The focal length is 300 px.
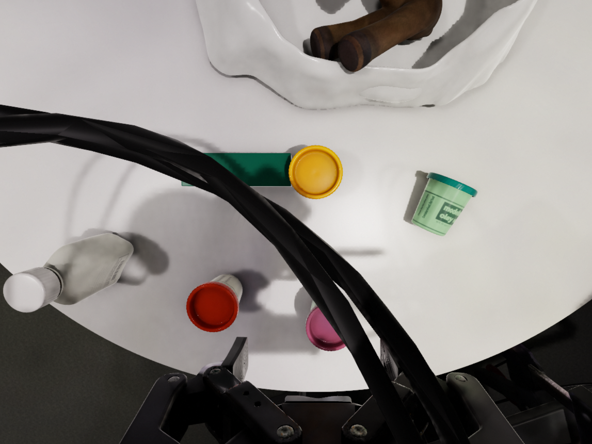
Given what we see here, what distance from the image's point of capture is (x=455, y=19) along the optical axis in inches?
12.20

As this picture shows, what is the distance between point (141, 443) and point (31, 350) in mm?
1460

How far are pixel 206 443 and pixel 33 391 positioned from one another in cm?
68.5

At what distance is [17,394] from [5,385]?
0.055 meters

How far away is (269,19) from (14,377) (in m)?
1.579

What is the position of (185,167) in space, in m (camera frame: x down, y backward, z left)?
(-0.010, -0.057, 0.020)

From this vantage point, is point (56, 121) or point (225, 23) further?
point (225, 23)

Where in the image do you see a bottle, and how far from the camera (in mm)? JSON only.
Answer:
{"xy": [96, 254], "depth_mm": 290}

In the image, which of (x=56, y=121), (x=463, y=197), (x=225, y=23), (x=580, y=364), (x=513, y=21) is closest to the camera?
(x=56, y=121)

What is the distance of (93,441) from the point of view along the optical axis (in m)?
1.178

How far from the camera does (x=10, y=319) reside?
114.2 cm

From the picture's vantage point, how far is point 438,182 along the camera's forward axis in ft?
0.971

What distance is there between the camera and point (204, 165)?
0.185ft

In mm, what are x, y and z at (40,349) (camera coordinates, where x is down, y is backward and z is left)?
(478, -1150, 956)

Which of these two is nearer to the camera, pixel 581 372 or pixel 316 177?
pixel 316 177

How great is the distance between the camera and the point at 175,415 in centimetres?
14.1

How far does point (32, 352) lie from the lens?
1.152 meters

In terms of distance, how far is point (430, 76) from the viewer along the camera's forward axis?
27.2 cm

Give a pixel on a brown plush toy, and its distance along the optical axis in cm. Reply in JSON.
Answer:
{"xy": [402, 18], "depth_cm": 25.1}

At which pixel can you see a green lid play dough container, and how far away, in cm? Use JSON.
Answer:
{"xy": [448, 206], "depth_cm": 29.2}
